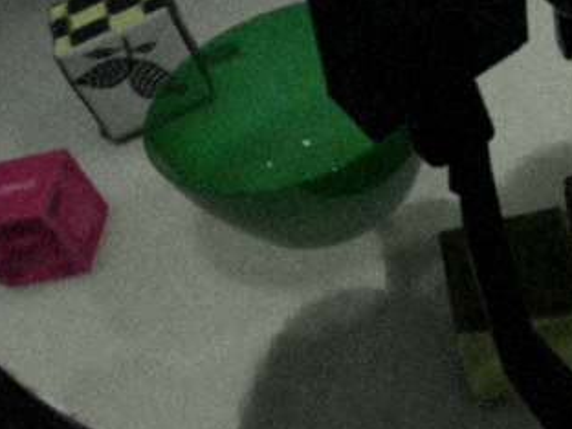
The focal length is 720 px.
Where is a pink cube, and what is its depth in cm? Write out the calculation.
Location: (46, 224)
Edges: (16, 158), (43, 280)
Apparent size = √((43 - 16)² + (280 - 158)²) = 125 px
True size ≈ 7.4 cm
Depth = focal length · true size / apparent size = 720 · 7.4 / 125 = 42.6 cm
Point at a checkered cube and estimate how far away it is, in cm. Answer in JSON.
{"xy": [101, 43], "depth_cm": 45.9}
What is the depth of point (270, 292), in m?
0.382
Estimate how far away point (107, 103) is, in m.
0.483
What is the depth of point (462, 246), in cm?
30.6
